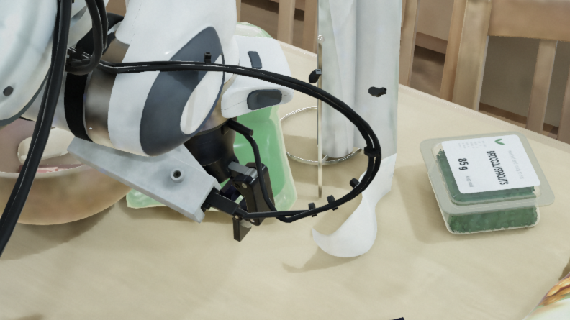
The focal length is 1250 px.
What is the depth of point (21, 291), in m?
1.359
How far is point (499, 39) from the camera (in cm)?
279.1
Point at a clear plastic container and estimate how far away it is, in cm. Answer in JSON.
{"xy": [510, 190], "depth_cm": 142.5}
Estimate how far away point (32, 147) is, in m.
0.528
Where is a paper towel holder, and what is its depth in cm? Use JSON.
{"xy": [319, 146], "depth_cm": 144.2}
